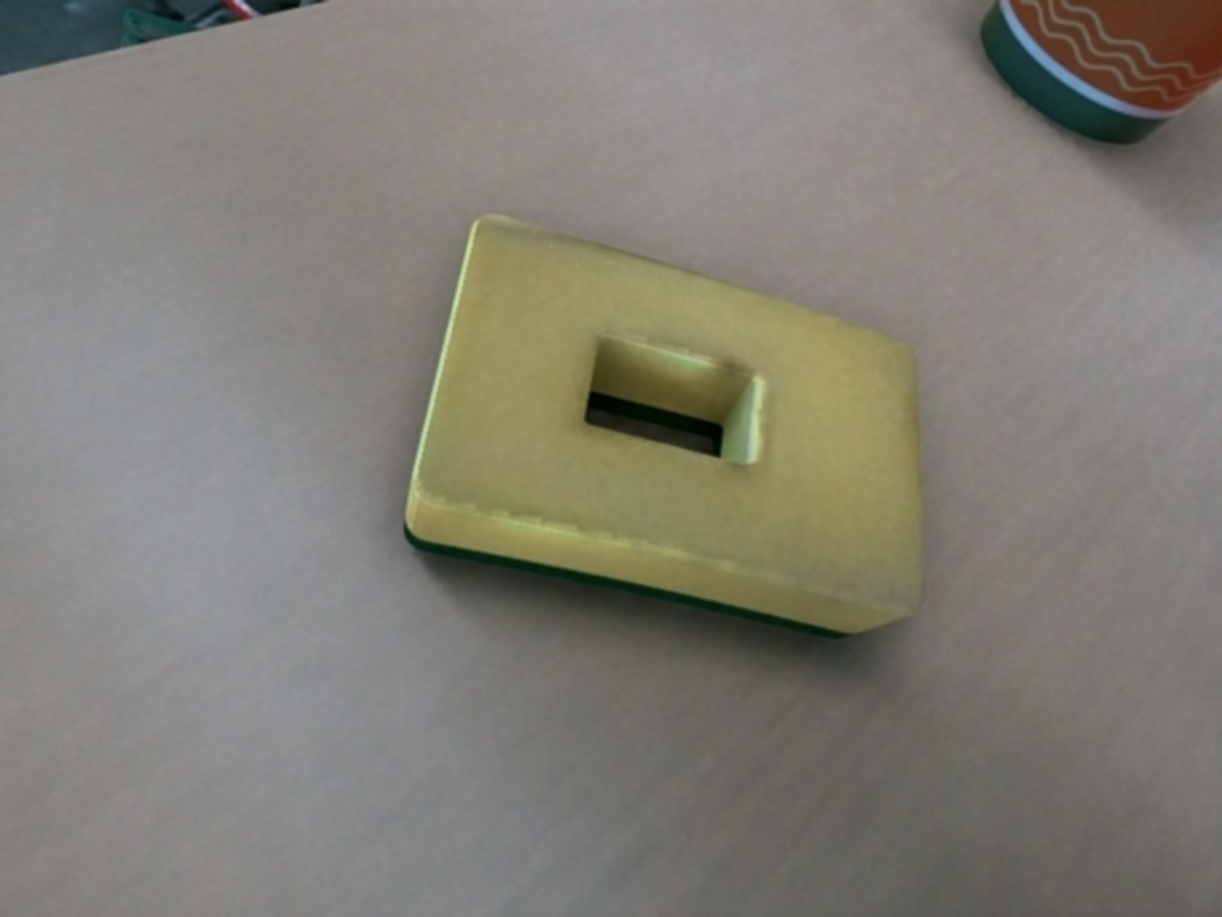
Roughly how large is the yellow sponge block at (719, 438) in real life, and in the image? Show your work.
Physical size ≈ 9.7 cm
Edges: (435, 377), (920, 481)
Size in the image = sqrt((920 - 435)^2 + (481 - 377)^2) = 496 px
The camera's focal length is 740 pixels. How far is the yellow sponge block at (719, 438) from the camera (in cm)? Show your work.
Distance = focal length * physical size / size in the image = 740 * 9.7 / 496 = 14.5 cm
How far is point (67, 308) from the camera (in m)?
0.151
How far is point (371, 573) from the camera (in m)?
0.143
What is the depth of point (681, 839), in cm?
13.5
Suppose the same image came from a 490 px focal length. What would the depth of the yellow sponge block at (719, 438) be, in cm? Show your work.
Distance = focal length * physical size / size in the image = 490 * 9.7 / 496 = 9.6 cm
